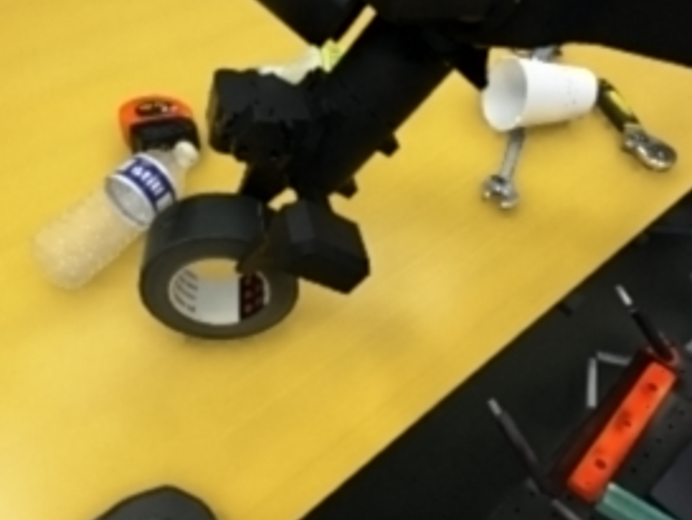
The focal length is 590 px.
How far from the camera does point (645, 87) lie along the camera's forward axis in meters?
0.849

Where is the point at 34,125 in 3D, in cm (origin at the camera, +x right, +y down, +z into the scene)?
(-36.8, -15.8, 66.2)

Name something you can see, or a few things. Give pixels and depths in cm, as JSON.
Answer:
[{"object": "white paper cup", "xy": [538, 82], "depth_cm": 69.6}, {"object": "black tape roll", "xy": [252, 305], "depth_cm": 48.5}, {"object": "yellow black handled wrench", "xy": [640, 148], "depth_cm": 73.0}, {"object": "silver wrench", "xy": [503, 186], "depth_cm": 66.5}, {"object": "clear plastic water bottle", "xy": [117, 214], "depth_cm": 51.6}]

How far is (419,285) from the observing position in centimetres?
57.4

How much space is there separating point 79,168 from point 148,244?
25.2 cm

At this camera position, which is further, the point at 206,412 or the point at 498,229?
the point at 498,229

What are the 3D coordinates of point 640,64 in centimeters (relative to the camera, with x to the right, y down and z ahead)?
(40.8, -27.4, 88.8)

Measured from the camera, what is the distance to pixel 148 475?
0.421 m

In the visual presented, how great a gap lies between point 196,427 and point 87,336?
0.432 feet

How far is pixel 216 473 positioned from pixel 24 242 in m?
0.305

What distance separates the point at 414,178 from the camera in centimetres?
67.4

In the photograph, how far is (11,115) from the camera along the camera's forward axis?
670 millimetres

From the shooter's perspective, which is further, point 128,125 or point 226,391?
point 128,125

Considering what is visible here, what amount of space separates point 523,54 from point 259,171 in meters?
0.580

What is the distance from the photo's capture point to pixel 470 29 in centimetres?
30.1

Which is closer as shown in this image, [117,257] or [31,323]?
[31,323]

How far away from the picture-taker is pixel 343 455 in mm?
453

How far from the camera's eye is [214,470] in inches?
16.95
